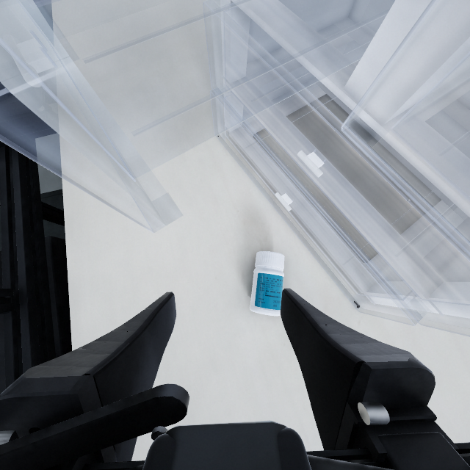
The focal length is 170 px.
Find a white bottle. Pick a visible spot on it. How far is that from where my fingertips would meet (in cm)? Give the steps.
Where the fingertips would meet: at (228, 301), depth ≈ 11.9 cm
White bottle: at (266, 291), depth ≈ 18.9 cm
Forward = object depth - fingertip depth = 18.9 - 11.9 = 7.0 cm
Right of the fingertips ≈ 4.0 cm
Down from the fingertips ≈ 1.7 cm
Straight-line distance = sqrt(forward^2 + right^2 + down^2) = sqrt(7.0^2 + 4.0^2 + 1.7^2) = 8.2 cm
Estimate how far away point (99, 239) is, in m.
0.237
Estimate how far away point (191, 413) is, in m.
0.189
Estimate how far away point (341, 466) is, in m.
0.030
